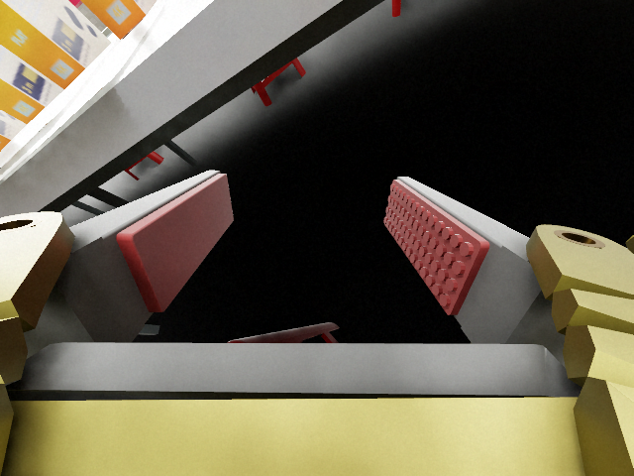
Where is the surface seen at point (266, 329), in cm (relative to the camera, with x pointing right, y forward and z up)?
(-19.5, 85.6, -35.7)

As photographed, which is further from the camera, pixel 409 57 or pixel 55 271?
pixel 409 57

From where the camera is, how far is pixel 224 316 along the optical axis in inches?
38.33

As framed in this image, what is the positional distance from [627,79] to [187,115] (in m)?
1.242

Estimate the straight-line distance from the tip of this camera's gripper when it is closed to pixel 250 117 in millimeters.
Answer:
1882

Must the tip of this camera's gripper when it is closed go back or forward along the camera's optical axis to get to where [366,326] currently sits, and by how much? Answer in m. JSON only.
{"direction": "forward", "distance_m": 0.603}

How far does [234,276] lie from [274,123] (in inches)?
41.47

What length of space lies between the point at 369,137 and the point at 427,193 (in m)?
1.105

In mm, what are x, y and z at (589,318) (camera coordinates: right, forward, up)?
(27, 22, -8)

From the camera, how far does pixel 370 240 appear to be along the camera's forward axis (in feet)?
2.710

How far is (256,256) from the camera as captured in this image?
1.045 metres

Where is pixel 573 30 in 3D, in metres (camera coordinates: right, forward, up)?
(0.968, 0.832, 0.785)

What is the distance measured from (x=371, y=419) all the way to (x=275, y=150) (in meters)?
1.461

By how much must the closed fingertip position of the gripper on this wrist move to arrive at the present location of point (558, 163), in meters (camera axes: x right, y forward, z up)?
(0.736, 0.564, 0.207)

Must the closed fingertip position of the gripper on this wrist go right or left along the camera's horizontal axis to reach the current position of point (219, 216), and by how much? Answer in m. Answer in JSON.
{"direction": "left", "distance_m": 0.034}

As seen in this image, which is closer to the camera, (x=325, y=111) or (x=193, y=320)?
(x=193, y=320)

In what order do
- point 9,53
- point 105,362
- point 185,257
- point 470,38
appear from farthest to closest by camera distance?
point 470,38 → point 9,53 → point 185,257 → point 105,362

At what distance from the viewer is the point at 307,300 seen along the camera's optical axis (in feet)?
2.734

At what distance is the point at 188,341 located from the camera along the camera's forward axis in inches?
39.45

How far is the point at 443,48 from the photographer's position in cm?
109.2

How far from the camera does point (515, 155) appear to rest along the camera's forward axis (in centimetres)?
73.1

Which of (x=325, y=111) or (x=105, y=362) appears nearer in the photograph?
(x=105, y=362)

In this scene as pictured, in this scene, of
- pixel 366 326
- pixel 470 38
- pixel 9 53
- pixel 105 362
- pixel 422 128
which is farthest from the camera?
pixel 470 38

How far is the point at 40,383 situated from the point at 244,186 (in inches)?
55.49

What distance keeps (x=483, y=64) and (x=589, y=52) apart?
12.17 inches

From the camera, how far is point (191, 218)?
2.57 inches

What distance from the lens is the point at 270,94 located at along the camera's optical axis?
5.542 feet
